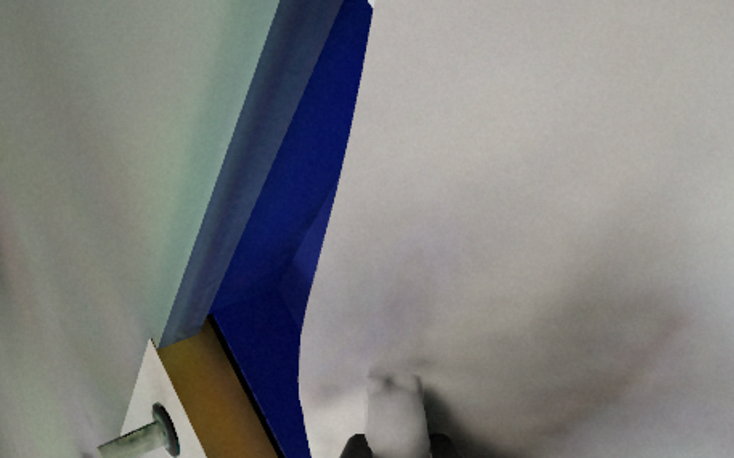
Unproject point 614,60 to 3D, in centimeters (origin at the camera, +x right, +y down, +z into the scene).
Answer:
(2.7, -1.9, 9.0)

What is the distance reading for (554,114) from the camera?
0.316 feet

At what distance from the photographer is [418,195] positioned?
110mm

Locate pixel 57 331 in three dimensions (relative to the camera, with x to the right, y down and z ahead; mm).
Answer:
(-292, 97, 765)

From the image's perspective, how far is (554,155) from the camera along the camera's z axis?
9.8 cm

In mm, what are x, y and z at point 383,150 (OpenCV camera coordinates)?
(2, -11, 110)

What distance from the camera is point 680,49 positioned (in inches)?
3.40

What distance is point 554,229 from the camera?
10.3 cm

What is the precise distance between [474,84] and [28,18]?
1.731 ft

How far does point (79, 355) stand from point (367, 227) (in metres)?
0.657

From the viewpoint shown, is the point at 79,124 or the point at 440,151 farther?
the point at 79,124

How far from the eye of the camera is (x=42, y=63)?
552mm

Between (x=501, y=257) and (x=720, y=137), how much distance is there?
0.104 feet

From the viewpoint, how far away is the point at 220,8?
0.321 meters

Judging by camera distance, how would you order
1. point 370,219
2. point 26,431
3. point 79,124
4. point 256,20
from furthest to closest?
1. point 26,431
2. point 79,124
3. point 256,20
4. point 370,219

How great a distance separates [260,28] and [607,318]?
224 mm

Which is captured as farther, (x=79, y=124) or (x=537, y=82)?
(x=79, y=124)

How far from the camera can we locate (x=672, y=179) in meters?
0.093

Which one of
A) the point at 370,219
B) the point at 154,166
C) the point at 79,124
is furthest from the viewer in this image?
the point at 79,124

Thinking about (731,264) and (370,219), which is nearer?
(731,264)

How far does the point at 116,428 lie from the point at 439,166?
0.629 meters

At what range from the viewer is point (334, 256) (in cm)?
12.1

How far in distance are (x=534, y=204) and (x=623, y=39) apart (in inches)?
0.92
